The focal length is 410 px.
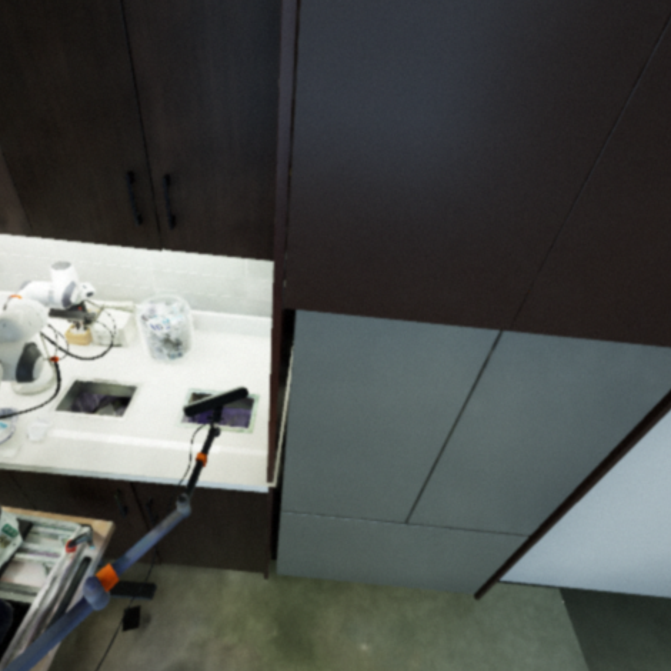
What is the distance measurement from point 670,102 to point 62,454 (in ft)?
5.708

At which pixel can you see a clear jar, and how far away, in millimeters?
(163, 347), 1622 millimeters

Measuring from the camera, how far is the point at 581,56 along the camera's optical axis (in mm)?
565

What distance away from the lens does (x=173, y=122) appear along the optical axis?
3.270 feet

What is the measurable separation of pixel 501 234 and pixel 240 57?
0.715 metres

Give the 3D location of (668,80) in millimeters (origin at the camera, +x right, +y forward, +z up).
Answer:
(460, 586, 356)

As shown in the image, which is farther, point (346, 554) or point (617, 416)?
point (346, 554)

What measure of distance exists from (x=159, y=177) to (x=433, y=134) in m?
0.802

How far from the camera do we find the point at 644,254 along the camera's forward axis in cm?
76.6

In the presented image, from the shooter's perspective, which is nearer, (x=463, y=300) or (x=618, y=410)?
(x=463, y=300)

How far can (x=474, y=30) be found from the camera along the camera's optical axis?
0.543 m

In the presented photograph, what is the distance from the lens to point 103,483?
135.3 cm

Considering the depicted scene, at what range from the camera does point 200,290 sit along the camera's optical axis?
1748 mm

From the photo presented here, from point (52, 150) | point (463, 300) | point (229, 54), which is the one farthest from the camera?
point (52, 150)

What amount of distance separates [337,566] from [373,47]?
1.867 meters

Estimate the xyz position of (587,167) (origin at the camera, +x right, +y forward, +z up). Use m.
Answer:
(0.395, 0.664, 0.267)

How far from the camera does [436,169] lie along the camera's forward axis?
66.3 centimetres

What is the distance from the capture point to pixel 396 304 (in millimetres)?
842
